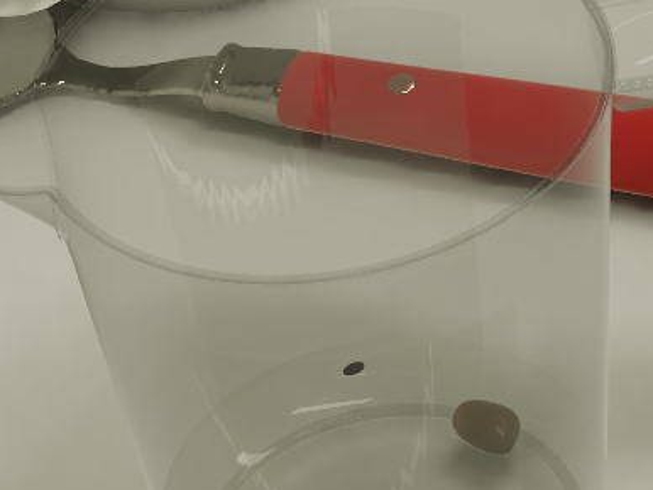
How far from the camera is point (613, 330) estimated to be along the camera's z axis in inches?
26.70

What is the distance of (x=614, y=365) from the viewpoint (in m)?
0.672

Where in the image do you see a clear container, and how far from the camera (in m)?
(244,95), 0.637 m

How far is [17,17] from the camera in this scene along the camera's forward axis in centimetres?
75.3

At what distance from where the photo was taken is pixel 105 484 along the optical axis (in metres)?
0.666
